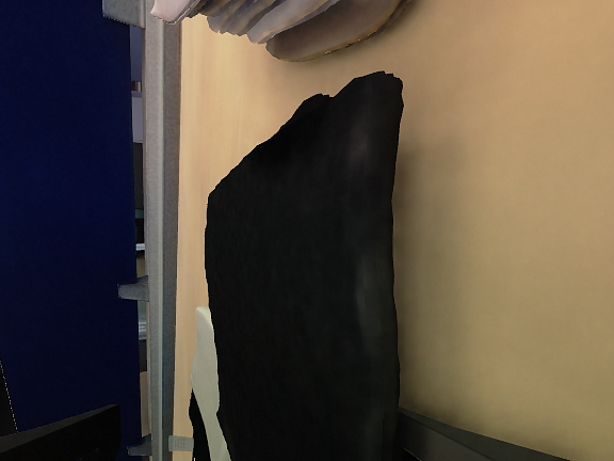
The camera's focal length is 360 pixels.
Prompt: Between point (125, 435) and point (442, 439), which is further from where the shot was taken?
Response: Point (125, 435)

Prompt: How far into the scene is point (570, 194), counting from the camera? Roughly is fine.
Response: 3 inches

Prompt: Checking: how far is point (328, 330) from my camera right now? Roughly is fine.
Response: 4 inches

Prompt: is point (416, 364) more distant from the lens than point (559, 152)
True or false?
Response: True

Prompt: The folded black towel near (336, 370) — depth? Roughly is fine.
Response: 4 inches

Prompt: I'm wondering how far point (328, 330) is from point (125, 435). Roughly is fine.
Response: 49 inches

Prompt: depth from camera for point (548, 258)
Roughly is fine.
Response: 3 inches

